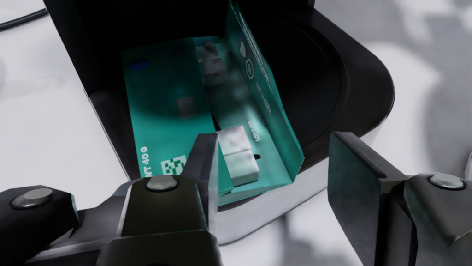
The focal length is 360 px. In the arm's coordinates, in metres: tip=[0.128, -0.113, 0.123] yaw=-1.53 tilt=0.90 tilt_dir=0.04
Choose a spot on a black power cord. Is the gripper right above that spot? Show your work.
Black power cord: pixel (11, 22)
Going straight down, the gripper lands at: (259, 258)
Gap right in the image ≈ -0.184 m
Gap up in the image ≈ 0.179 m
Image right, in the arm's axes = (cos(yaw), sin(yaw)) = (cos(-1.53), sin(-1.53)) = (0.041, -0.999)
Image up, in the arm's axes = (-sin(yaw), cos(yaw)) = (0.999, 0.041)
Move = gap right × image right + gap up × image up = -0.184 × (0.041, -0.999) + 0.179 × (0.999, 0.041) = (0.171, 0.191) m
Goal = tip + move = (0.128, -0.113) + (0.171, 0.191) = (0.299, 0.078) m
Distance to move = √(0.171² + 0.191²) = 0.256 m
Lined up (within 0.02 m)? 0.256 ≥ 0.02, so no
